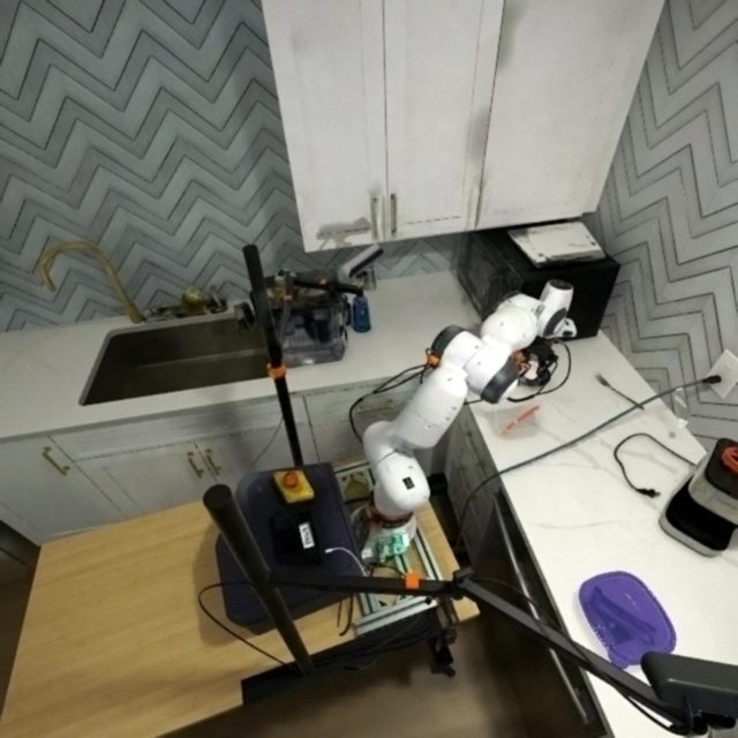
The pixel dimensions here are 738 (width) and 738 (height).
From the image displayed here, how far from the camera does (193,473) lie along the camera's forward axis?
182.8cm

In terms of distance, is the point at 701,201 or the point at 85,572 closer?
the point at 701,201

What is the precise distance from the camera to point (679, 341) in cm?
133.5

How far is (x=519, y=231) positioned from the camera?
5.212ft

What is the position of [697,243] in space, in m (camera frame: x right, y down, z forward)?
(0.936, -0.357, 1.222)

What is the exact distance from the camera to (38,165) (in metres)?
1.495

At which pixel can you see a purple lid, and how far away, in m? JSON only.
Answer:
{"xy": [607, 601], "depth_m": 0.976}

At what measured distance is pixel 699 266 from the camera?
1.226 m

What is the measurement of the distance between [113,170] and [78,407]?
869 millimetres

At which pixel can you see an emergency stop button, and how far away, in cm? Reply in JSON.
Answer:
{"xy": [294, 482], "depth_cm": 117.9}

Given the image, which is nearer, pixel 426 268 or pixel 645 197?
pixel 645 197

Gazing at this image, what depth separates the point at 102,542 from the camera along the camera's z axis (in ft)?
4.449

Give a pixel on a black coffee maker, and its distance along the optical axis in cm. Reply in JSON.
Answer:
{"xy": [712, 519], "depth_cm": 110.1}

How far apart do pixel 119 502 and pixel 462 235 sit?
187.6 cm

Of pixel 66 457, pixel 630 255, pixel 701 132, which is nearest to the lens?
pixel 701 132

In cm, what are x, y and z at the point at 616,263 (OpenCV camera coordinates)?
(83.9, -35.8, 145.3)

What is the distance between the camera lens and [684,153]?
1218mm

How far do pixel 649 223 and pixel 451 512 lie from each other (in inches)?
59.27

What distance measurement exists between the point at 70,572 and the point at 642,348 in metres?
1.989

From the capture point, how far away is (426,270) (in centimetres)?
205.8
